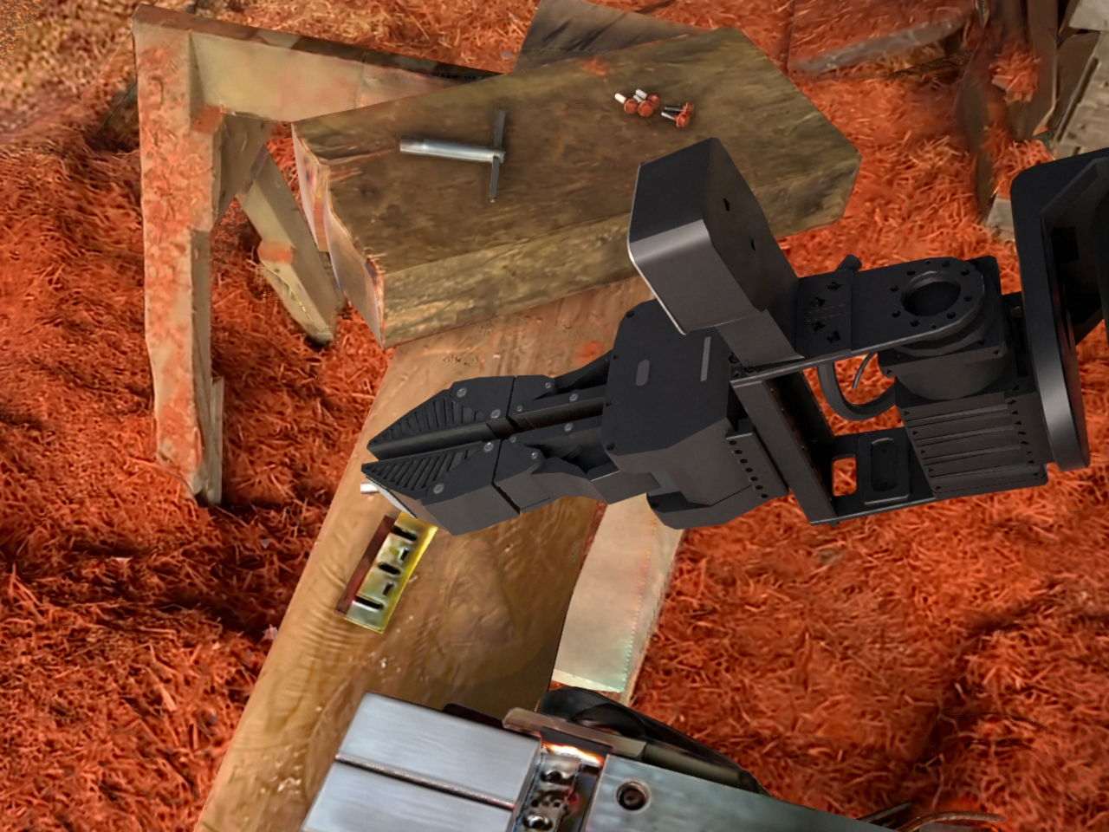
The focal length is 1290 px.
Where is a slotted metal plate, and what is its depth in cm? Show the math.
Position in the image: (375, 604)
Edge pixels: (361, 557), (407, 581)
Span in the image = √((407 - 361)² + (581 - 557)²) = 52 px
True span ≈ 3.2 cm
Distance from the camera = focal length × true span / span in the image = 1290 × 3.2 / 52 = 79.4 cm
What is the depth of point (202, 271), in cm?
133.9
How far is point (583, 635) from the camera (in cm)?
156.4
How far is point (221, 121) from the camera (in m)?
1.30
